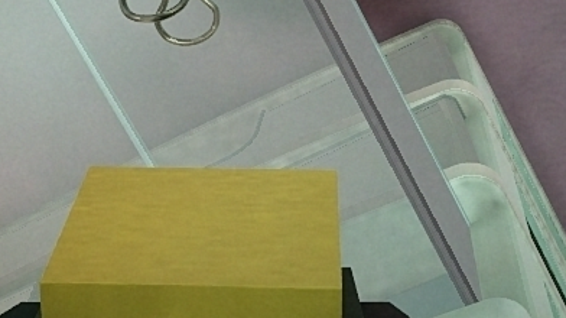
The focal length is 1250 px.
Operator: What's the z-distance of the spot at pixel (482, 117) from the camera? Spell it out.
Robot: Thirty-five centimetres
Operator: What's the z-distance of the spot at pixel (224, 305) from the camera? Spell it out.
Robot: Fifteen centimetres
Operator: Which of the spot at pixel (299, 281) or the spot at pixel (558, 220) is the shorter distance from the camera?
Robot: The spot at pixel (299, 281)
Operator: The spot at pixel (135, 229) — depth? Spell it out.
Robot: Sixteen centimetres
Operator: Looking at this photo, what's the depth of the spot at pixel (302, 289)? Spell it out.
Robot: Fourteen centimetres
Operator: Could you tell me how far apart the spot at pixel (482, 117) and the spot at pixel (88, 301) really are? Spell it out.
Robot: Twenty-two centimetres
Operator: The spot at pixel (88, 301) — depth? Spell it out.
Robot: Fifteen centimetres
